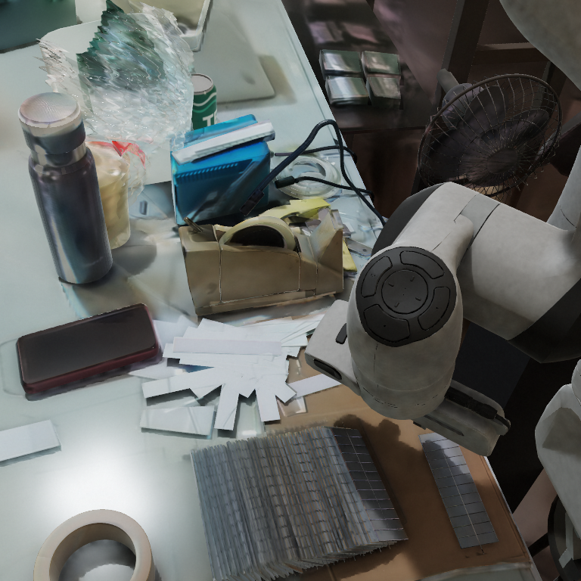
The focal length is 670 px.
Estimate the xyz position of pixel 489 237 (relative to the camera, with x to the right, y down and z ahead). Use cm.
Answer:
(14.9, -4.0, 50.4)

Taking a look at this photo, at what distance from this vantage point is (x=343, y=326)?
2.011 feet

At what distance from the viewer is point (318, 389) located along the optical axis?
773 millimetres

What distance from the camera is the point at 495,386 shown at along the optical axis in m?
0.965

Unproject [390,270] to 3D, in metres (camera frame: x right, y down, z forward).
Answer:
(0.070, -0.014, 0.468)

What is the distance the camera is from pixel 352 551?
0.633 meters

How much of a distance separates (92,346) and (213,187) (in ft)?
0.946

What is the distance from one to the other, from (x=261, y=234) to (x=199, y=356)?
0.537ft

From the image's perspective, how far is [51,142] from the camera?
2.342 ft

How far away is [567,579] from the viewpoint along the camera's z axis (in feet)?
3.277

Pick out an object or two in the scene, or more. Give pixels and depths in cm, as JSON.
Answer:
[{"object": "dark flask", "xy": [75, 240], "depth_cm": 81.1}, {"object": "white strip", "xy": [318, 381], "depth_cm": 78.1}, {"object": "beige tape holder", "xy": [313, 266], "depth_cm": 84.6}, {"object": "brown tape roll", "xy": [77, 535], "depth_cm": 62.1}]

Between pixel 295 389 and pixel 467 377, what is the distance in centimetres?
39.2

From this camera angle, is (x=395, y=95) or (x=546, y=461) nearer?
(x=546, y=461)

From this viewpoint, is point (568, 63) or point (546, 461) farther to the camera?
point (568, 63)

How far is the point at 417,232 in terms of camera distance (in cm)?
49.9

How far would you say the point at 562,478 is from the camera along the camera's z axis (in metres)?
0.320

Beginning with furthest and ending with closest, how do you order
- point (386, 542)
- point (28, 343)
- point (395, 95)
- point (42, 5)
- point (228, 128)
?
1. point (395, 95)
2. point (42, 5)
3. point (228, 128)
4. point (28, 343)
5. point (386, 542)

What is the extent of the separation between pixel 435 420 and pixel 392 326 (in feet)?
0.686
